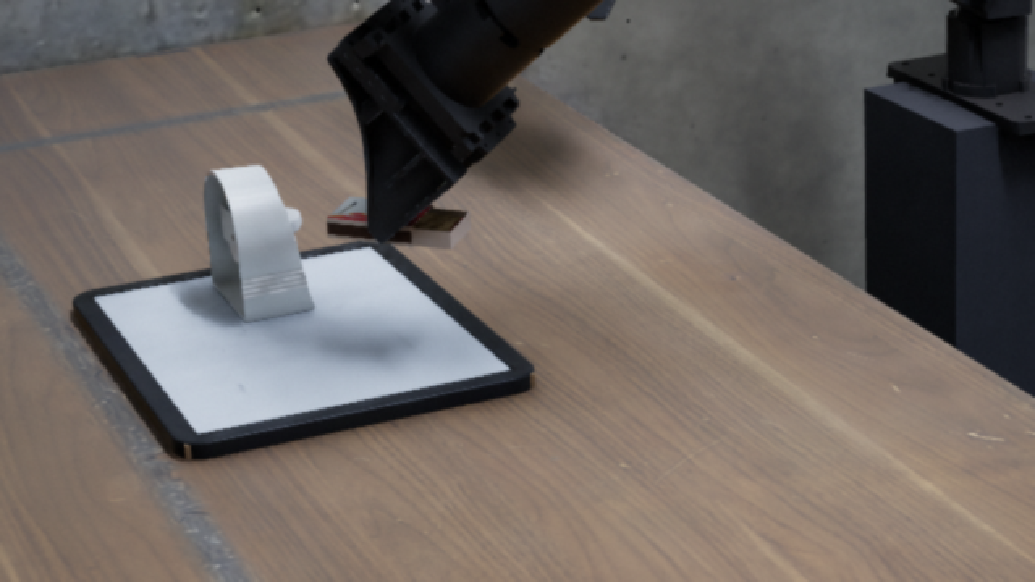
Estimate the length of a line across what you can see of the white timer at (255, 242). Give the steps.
Real span: about 9.5 cm
Opposite edges: (244, 166), (267, 318)
Apparent span = sqrt((267 - 244)^2 + (318 - 166)^2) = 154 px
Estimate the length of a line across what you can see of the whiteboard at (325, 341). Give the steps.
Real span: about 21.9 cm
Opposite edges: (119, 379), (473, 315)
Apparent span = sqrt((473 - 119)^2 + (379 - 315)^2) = 360 px
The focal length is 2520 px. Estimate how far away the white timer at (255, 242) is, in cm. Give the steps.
Distance = focal length * real span / apparent span = 2520 * 9.5 / 154 = 155.5 cm
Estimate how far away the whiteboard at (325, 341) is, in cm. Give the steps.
Distance = focal length * real span / apparent span = 2520 * 21.9 / 360 = 153.3 cm
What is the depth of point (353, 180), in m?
1.85
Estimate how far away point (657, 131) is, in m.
2.45
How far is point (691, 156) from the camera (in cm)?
246.7
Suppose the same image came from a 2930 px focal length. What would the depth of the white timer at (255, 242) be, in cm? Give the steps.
Distance = focal length * real span / apparent span = 2930 * 9.5 / 154 = 180.7 cm
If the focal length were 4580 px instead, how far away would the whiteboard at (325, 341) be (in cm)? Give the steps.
Distance = focal length * real span / apparent span = 4580 * 21.9 / 360 = 278.6 cm
